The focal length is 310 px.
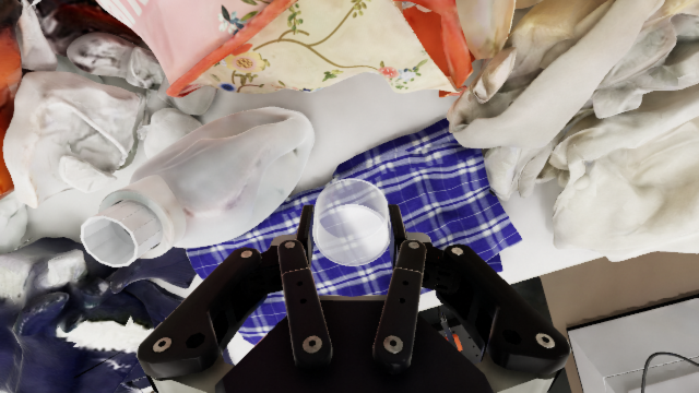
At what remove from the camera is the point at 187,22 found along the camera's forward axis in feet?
0.785

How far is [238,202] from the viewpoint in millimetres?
266

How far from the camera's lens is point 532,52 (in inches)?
11.55

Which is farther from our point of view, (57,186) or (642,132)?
(57,186)

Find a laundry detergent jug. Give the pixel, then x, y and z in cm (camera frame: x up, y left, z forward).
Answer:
(206, 175), at (1.7, 11.5, 25.3)

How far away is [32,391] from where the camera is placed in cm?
52.1

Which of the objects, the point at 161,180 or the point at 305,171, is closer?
the point at 161,180

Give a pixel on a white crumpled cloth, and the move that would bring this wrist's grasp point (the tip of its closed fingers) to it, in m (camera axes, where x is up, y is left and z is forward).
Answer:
[96,128], offset (0.096, 0.311, 0.190)

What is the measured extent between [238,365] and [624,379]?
6.202ft

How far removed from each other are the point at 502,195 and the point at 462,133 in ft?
0.467

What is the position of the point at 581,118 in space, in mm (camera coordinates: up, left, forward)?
(89, -264, 355)

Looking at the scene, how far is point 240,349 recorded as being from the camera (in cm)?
64.8

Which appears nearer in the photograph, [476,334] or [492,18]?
[476,334]

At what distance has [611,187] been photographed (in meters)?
0.355

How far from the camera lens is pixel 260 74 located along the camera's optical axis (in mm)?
278

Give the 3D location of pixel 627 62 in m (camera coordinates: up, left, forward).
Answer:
(0.119, -0.248, 0.278)

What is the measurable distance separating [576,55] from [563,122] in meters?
0.075

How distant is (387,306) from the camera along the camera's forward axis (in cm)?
10.8

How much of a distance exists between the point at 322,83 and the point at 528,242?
1.440ft
